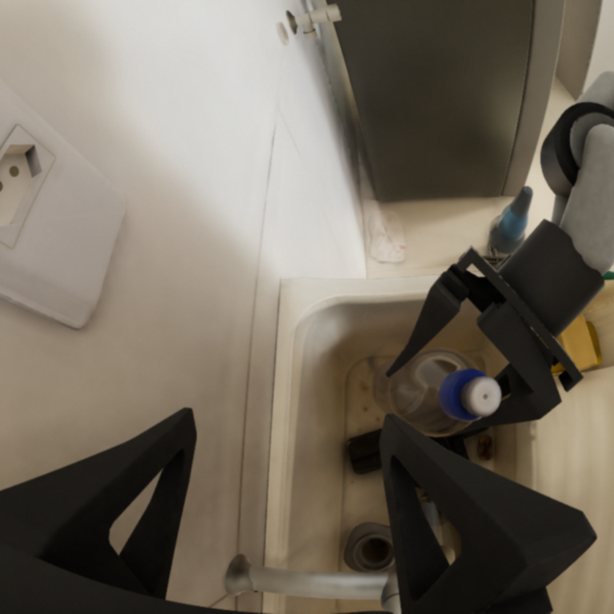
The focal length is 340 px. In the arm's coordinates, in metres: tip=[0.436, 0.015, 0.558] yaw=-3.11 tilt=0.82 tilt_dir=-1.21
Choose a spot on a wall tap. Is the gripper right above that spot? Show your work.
Wall tap: pixel (283, 583)
Spot straight below the gripper: (380, 432)
Offset right in the picture: about -0.045 m
Offset up in the picture: about -0.123 m
Picture right, in the arm's axes = (cos(yaw), sin(yaw)) = (cos(-3.11), sin(-3.11)) = (-1.000, -0.032)
Picture up, in the arm's axes = (-sin(yaw), cos(yaw)) = (0.032, -1.000)
Move = offset right * picture right + offset up * picture up = -0.045 * (-1.000, -0.032) + (-0.123) * (0.032, -1.000) = (0.041, 0.124) m
New position = tip + move = (0.436, 0.015) + (0.041, 0.124) = (0.477, 0.139) m
Distance to move = sqrt(0.041^2 + 0.124^2) = 0.131 m
Lined up (within 0.02 m)? 0.131 >= 0.02, so no
